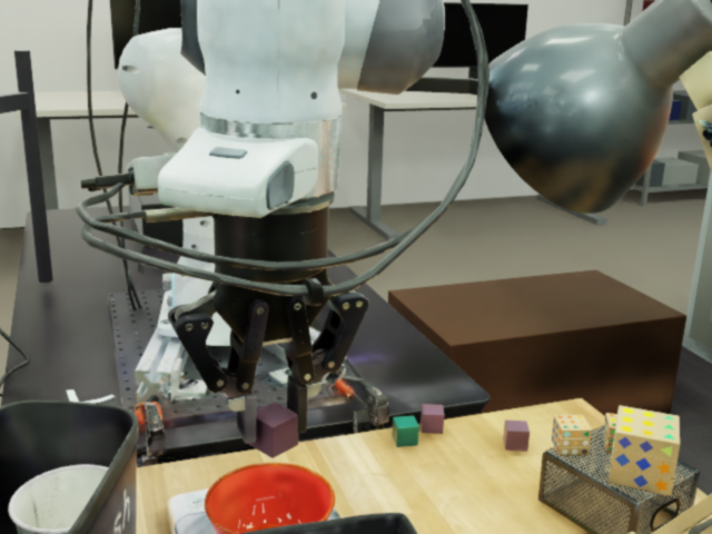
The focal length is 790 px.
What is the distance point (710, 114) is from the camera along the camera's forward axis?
0.516m

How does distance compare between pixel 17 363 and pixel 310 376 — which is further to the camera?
pixel 17 363

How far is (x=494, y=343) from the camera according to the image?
2196 mm

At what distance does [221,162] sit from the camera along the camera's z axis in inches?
17.32

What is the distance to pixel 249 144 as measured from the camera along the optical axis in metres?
0.457

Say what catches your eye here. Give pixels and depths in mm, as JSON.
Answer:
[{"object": "patterned cube", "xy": [564, 431], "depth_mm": 783}, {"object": "purple block", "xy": [274, 444], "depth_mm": 553}, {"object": "large colourful puzzle cube", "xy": [638, 433], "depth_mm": 729}, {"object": "desk lamp", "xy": [583, 101], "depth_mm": 562}]

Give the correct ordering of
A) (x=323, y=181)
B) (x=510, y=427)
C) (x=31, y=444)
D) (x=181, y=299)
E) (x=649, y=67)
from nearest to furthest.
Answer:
1. (x=323, y=181)
2. (x=649, y=67)
3. (x=31, y=444)
4. (x=510, y=427)
5. (x=181, y=299)

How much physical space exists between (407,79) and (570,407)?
1.977 ft

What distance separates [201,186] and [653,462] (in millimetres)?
513

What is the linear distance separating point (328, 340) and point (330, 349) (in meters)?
0.020

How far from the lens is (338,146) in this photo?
0.494m

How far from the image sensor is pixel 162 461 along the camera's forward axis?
0.892 metres

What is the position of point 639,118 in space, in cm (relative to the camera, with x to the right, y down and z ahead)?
(20.1, -10.5, 56.6)

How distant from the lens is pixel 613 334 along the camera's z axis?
7.649 feet

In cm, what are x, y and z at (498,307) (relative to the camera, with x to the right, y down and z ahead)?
(43.5, 12.4, 242.8)

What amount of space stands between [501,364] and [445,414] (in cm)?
124.4

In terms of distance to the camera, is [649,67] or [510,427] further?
[510,427]

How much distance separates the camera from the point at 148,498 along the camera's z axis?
80.6 centimetres
